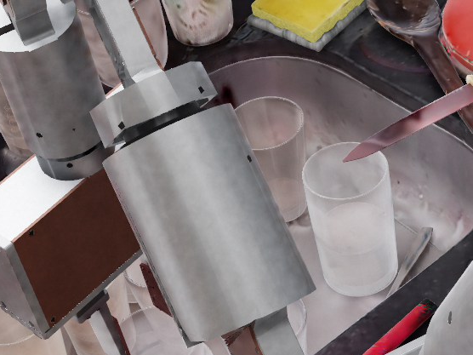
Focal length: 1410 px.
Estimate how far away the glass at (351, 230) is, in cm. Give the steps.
True size ~ 13.5 cm
Opposite edges: (341, 142), (360, 296)
Size in pixels = sqrt((360 - 341)**2 + (296 - 142)**2) = 155 px
Depth = focal length * true size / size in pixels = 1410 * 13.5 / 155 = 122.8 cm
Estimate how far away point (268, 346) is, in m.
0.693
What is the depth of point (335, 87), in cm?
130.0
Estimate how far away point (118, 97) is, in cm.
69.5
